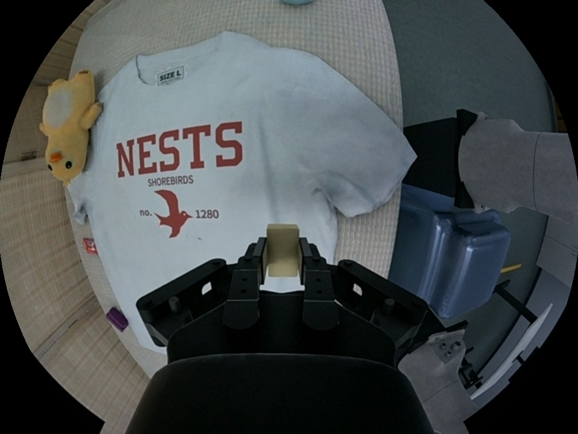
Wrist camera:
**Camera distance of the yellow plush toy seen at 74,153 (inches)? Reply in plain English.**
The camera is separated from the yellow plush toy seen at 74,153 by 8 in.

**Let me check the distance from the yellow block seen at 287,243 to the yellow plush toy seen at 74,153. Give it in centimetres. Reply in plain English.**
From the yellow block seen at 287,243 to the yellow plush toy seen at 74,153 it is 39 cm.

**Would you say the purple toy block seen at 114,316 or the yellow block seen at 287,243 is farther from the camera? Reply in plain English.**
Of the purple toy block seen at 114,316 and the yellow block seen at 287,243, the camera is farther from the purple toy block.

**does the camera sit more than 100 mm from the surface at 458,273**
Yes.

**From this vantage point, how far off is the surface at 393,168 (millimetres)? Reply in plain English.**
Seen from the camera, the surface at 393,168 lies at a depth of 250 mm.

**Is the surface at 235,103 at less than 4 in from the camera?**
No.

